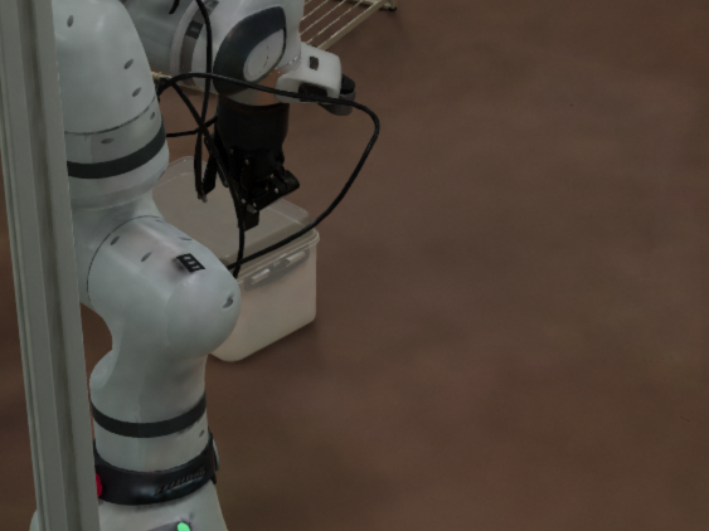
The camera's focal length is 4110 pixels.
Q: I'm wondering how far the point at (5,48) is from the white wire rack at pixel (328,44). Tell me briefly.
A: From the white wire rack at pixel (328,44) to the point at (5,48) it is 2.1 m.
Q: I'm wondering how far the point at (707,76) is from the point at (179,112). Tell me briefly.
A: From the point at (179,112) to the point at (707,76) it is 0.6 m.
Q: I'm wondering how far the point at (435,282) is from the point at (527,145). Tell me briefly.
A: From the point at (527,145) to the point at (435,282) it is 0.3 m.
